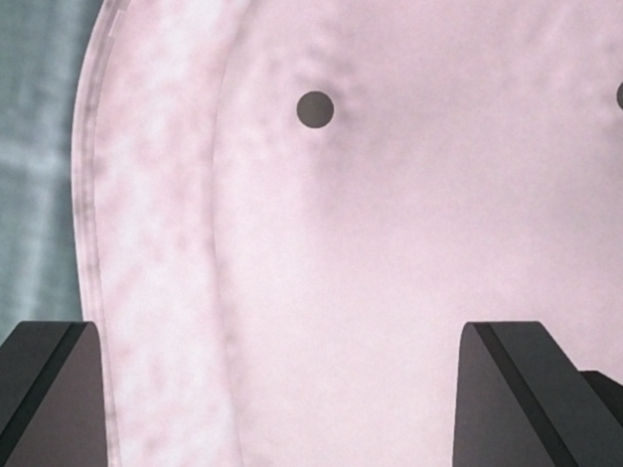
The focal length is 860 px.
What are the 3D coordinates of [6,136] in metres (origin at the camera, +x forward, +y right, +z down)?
(0.142, -0.051, -0.016)

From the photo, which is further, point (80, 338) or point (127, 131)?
point (127, 131)

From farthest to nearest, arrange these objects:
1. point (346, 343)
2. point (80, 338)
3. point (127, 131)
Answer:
point (346, 343) → point (127, 131) → point (80, 338)

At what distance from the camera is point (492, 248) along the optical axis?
0.446 ft

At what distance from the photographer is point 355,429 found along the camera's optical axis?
146mm

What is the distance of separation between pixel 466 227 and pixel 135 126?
0.175 ft

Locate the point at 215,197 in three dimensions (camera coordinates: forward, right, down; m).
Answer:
(0.138, -0.016, -0.006)

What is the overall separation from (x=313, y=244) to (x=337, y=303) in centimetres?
1.1

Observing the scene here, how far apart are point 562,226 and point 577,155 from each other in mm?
11

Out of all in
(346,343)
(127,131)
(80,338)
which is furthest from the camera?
(346,343)

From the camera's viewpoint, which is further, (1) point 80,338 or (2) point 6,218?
(2) point 6,218

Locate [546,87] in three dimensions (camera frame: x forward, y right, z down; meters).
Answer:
(0.129, 0.035, -0.022)

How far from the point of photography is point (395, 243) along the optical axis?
137mm

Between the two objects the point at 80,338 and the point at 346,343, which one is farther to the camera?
the point at 346,343

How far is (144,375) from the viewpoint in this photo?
0.131 m

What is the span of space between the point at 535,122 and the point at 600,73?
0.012 meters

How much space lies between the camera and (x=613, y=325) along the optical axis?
0.137m

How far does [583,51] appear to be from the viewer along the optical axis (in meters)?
0.128

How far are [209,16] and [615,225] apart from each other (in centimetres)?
7.0

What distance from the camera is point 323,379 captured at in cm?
14.4

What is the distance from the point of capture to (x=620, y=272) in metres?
0.135

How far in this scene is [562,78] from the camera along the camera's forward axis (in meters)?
0.129
